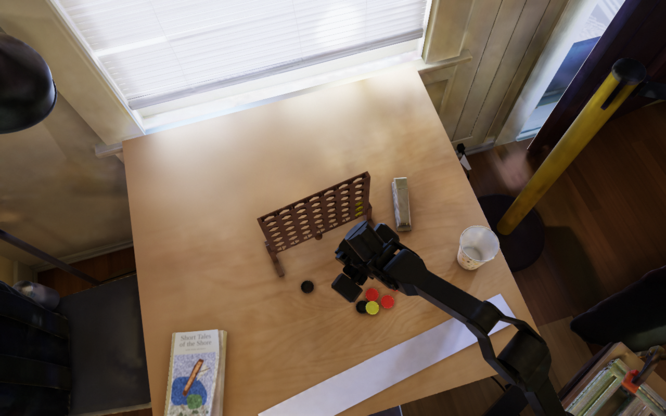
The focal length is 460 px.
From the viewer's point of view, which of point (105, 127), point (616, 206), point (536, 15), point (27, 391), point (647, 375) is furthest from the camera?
point (616, 206)

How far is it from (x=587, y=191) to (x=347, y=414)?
5.175ft

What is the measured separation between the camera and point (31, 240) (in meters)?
1.79

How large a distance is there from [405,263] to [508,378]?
0.25 metres

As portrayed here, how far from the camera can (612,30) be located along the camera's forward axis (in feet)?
4.70

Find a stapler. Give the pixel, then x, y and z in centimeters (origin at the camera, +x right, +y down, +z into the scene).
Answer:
(399, 183), at (17.1, -6.2, 119.6)

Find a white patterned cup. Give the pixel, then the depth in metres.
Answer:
(474,256), 1.161 metres

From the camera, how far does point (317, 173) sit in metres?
1.28

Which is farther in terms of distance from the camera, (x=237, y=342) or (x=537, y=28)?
(x=537, y=28)

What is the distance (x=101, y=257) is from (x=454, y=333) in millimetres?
1583

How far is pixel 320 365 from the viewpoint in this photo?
42.34 inches

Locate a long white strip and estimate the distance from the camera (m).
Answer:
(331,403), 1.040 m

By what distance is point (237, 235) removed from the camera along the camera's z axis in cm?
121.8

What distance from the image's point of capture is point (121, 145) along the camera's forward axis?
1.40 metres

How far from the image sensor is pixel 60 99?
121.2 centimetres

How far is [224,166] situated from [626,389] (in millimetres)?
1114

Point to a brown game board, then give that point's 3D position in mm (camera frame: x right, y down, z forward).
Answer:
(323,205), at (-20, -6, 1019)

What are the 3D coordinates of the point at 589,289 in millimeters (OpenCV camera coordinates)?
(1031, 329, 1865)

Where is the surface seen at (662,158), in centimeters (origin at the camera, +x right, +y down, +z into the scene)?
(148.6, -22.4, 209.3)

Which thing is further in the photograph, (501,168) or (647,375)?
(501,168)

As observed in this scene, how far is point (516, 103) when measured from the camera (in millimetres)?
1856
